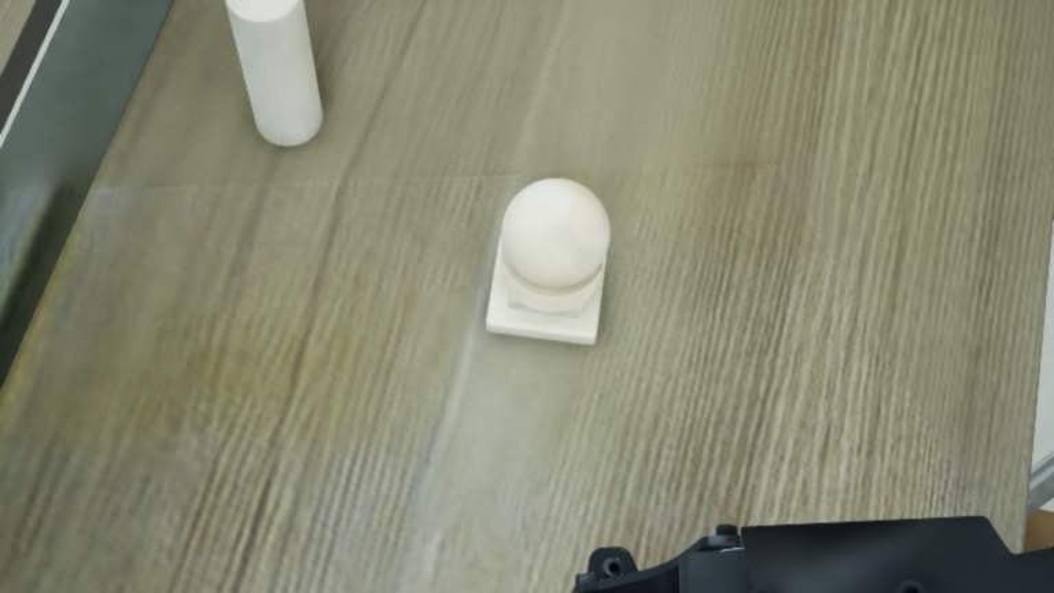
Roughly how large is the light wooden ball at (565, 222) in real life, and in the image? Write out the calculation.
Physical span ≈ 4.0 cm
Endpoints: (517, 271), (594, 194)
Apparent span = √((594 − 517)² + (271 − 194)²) = 109 px
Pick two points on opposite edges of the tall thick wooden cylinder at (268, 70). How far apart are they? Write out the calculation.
Physical span ≈ 2.8 cm
Endpoints: (244, 75), (314, 63)
Apparent span = √((314 − 244)² + (75 − 63)²) = 71 px
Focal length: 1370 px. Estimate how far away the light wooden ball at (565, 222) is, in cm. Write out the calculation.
Distance from the camera = focal length × physical span / apparent span = 1370 × 4.0 / 109 = 50.3 cm
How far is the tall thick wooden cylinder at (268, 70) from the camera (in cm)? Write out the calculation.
Distance from the camera = focal length × physical span / apparent span = 1370 × 2.8 / 71 = 54.0 cm
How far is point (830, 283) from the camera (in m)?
0.58
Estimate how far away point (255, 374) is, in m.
0.55
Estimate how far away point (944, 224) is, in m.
0.59
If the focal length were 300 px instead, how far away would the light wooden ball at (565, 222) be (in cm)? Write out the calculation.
Distance from the camera = focal length × physical span / apparent span = 300 × 4.0 / 109 = 11.0 cm
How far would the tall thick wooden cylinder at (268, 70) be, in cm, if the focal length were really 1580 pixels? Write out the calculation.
Distance from the camera = focal length × physical span / apparent span = 1580 × 2.8 / 71 = 62.3 cm
